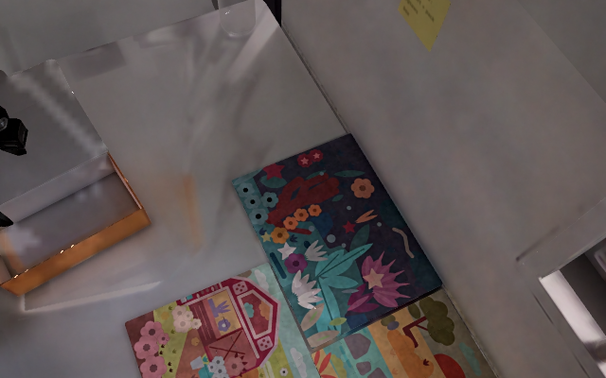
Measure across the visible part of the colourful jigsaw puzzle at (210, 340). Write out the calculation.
True size ≈ 6.3 cm
Opposite edges: (195, 347), (235, 329)
Size in pixels = √((235 − 195)² + (347 − 329)²) = 44 px
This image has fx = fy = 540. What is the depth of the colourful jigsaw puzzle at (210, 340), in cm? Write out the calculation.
Depth = focal length × true size ÷ size in pixels = 540 × 6.3 ÷ 44 = 77.3 cm
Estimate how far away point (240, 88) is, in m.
1.004
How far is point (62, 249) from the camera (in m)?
0.847
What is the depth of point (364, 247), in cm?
87.3
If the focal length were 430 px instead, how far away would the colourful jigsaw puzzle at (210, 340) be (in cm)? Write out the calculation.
Depth = focal length × true size ÷ size in pixels = 430 × 6.3 ÷ 44 = 61.6 cm
